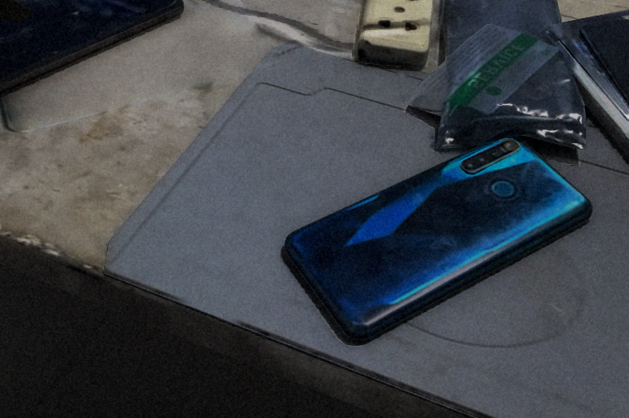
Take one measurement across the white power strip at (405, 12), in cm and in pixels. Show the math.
Actual size ≈ 4.8 cm
Endpoints: (365, 8), (432, 15)
Apparent size = √((432 - 365)² + (15 - 8)²) = 67 px
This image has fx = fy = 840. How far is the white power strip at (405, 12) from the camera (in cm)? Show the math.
Distance = focal length · actual size / apparent size = 840 · 4.8 / 67 = 60.2 cm
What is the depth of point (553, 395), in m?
0.390
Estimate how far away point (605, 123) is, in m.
0.520
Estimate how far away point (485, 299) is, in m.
0.429
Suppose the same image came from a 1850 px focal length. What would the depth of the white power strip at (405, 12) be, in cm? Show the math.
Distance = focal length · actual size / apparent size = 1850 · 4.8 / 67 = 132.5 cm
